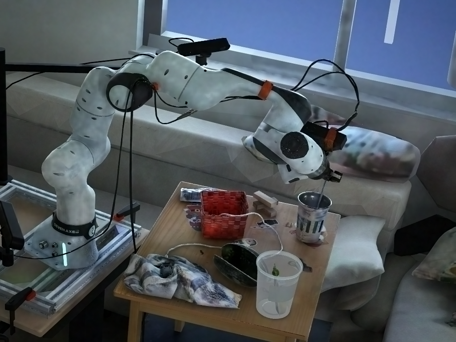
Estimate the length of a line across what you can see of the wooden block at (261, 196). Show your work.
Real span ≈ 7.7 cm
Opposite edges: (254, 192), (275, 205)
Apparent span = √((275 − 254)² + (205 − 192)²) = 25 px
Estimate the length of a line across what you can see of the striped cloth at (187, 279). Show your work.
Real span ≈ 26.3 cm
Opposite edges: (126, 268), (226, 287)
Apparent span = √((226 − 126)² + (287 − 268)²) = 102 px
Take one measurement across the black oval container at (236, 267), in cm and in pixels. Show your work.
Real span ≈ 10.2 cm
Opposite edges: (232, 280), (244, 245)
Apparent span = √((244 − 232)² + (280 − 245)²) = 37 px
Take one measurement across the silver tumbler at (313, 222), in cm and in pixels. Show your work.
Real span ≈ 14.5 cm
Opposite edges: (312, 243), (315, 192)
Apparent span = √((315 − 312)² + (243 − 192)²) = 51 px
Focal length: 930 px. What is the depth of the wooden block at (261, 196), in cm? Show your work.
Depth = focal length × real span / apparent span = 930 × 7.7 / 25 = 286.4 cm
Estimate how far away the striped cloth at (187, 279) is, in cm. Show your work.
Depth = focal length × real span / apparent span = 930 × 26.3 / 102 = 239.8 cm
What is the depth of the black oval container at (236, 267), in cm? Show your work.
Depth = focal length × real span / apparent span = 930 × 10.2 / 37 = 256.4 cm
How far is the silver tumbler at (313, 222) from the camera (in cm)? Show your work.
Depth = focal length × real span / apparent span = 930 × 14.5 / 51 = 264.4 cm
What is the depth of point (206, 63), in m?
2.988
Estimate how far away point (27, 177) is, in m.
3.892
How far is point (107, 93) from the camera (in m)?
2.370
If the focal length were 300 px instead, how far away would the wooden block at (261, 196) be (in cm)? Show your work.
Depth = focal length × real span / apparent span = 300 × 7.7 / 25 = 92.4 cm
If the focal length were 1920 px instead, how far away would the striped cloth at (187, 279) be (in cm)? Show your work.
Depth = focal length × real span / apparent span = 1920 × 26.3 / 102 = 495.1 cm
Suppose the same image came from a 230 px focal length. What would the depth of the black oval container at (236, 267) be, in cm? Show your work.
Depth = focal length × real span / apparent span = 230 × 10.2 / 37 = 63.4 cm
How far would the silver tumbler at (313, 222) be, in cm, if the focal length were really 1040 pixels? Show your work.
Depth = focal length × real span / apparent span = 1040 × 14.5 / 51 = 295.7 cm
